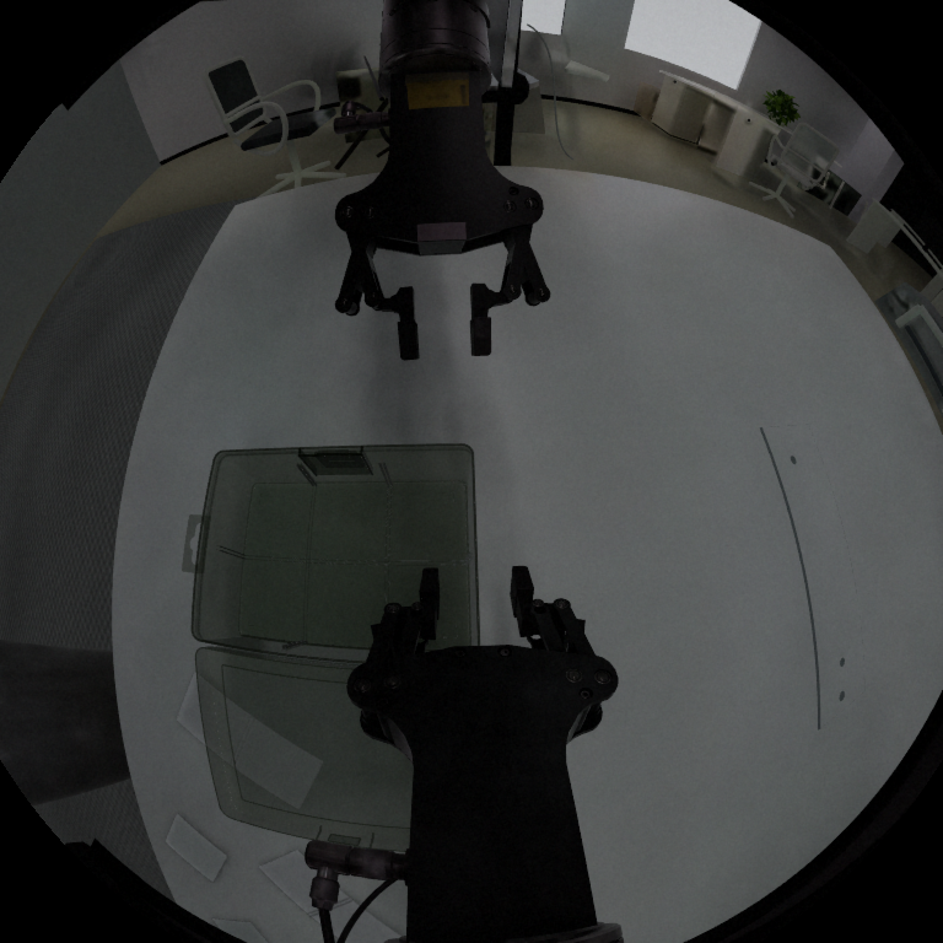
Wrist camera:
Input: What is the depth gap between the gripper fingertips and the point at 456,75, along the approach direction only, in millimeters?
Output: 36 millimeters
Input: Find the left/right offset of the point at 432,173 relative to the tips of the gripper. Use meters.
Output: left 0.018 meters
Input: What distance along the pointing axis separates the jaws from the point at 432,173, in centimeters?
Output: 3.0 centimeters
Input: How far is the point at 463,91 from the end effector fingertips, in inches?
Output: 9.3 inches
